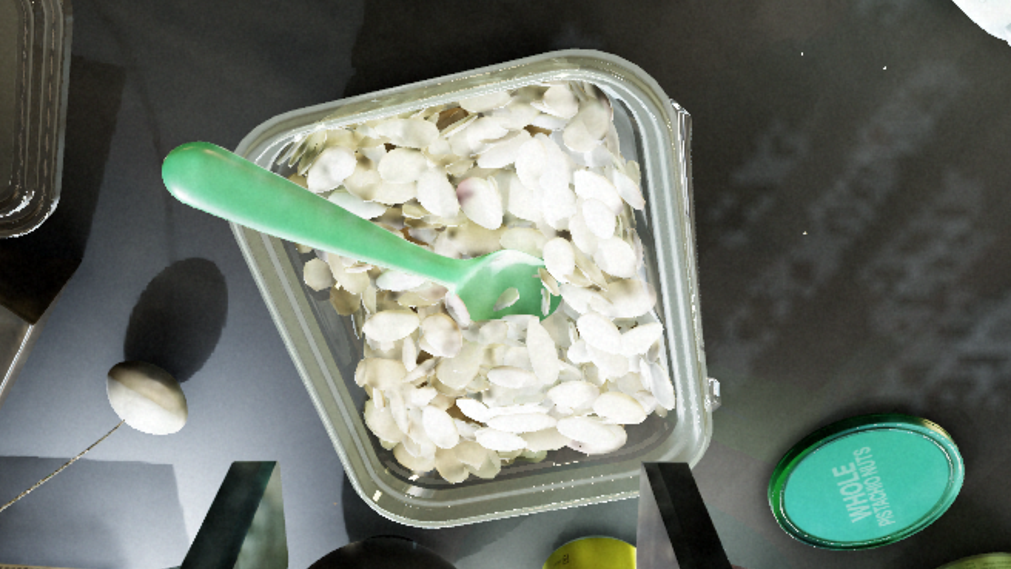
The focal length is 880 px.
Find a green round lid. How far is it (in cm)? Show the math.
Position in the image: (917, 463)
Edge pixels: (769, 505), (961, 457)
Size in pixels = sqrt((961 - 769)**2 + (505 - 457)**2) = 198 px
Physical size ~ 9.2 cm
Depth = focal length * physical size / size in pixels = 880 * 9.2 / 198 = 40.9 cm
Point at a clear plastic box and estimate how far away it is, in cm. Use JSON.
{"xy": [327, 381], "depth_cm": 32.3}
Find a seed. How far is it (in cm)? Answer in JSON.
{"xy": [335, 165], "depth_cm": 29.0}
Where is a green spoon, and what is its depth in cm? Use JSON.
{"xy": [481, 284], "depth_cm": 32.9}
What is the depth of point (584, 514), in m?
0.456
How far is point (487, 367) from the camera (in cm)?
33.2
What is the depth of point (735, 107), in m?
0.325
